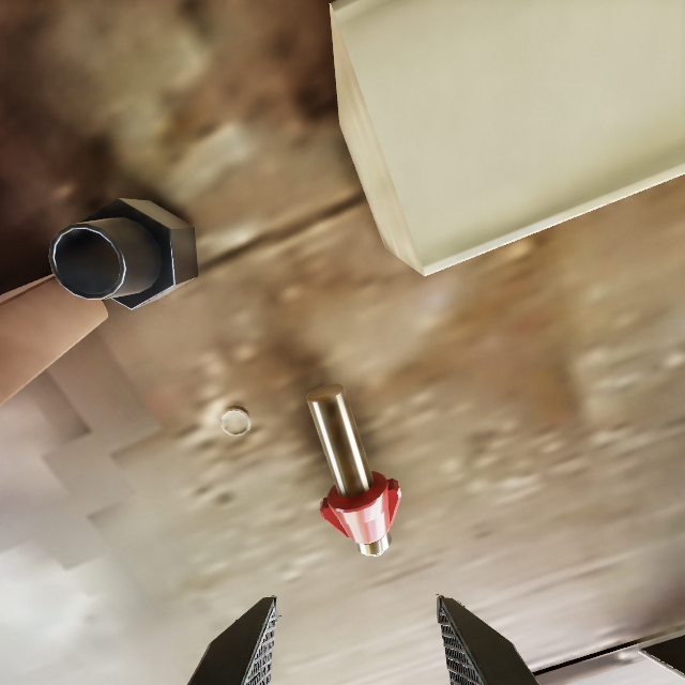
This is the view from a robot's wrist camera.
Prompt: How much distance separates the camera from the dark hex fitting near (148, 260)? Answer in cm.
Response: 8.6 cm.

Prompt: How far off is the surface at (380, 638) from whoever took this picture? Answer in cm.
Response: 14.7 cm.

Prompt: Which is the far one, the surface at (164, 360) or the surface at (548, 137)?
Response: The surface at (164, 360).

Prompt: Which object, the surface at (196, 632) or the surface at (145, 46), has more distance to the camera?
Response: The surface at (196, 632).

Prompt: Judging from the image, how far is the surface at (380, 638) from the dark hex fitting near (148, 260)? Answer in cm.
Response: 15.0 cm.

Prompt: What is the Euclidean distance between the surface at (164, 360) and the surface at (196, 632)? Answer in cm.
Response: 10.5 cm.

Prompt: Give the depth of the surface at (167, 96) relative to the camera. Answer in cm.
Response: 9.7 cm.

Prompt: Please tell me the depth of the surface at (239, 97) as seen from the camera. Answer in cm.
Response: 9.7 cm.

